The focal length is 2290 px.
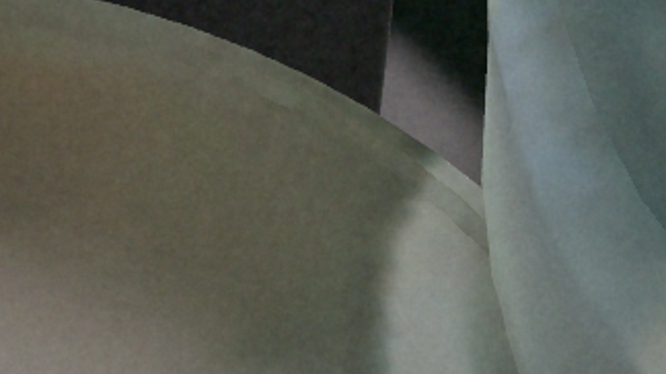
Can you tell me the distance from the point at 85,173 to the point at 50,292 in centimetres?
3.5

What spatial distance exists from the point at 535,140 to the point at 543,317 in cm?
2.9

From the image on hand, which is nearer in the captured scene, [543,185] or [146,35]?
[543,185]

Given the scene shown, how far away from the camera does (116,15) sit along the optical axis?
466 mm

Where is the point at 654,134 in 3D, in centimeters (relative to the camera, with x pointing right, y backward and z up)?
(4.6, -33.0, 0.8)

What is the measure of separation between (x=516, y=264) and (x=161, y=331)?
66 millimetres

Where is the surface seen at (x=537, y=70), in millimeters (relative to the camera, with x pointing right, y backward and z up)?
(31, -346, 17)

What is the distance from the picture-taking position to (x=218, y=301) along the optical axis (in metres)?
0.40

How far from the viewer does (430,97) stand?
990 mm

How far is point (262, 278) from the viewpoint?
1.343 ft

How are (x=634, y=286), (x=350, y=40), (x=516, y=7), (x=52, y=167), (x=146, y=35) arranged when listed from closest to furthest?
1. (x=634, y=286)
2. (x=516, y=7)
3. (x=52, y=167)
4. (x=146, y=35)
5. (x=350, y=40)

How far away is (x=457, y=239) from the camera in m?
0.42

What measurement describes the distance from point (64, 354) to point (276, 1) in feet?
1.49

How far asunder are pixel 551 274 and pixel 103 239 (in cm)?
10.6

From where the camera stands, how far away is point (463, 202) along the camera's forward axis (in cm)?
42.7

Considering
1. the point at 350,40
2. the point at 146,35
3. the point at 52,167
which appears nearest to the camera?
the point at 52,167

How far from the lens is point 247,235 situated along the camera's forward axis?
1.373 ft

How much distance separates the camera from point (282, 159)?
0.44 m

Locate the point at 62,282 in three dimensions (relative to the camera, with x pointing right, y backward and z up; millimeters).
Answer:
(-48, -404, -17)

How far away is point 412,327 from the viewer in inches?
15.82

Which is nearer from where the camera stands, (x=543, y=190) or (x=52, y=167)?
(x=543, y=190)

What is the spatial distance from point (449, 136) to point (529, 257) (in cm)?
62.0

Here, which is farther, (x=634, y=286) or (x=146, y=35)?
(x=146, y=35)
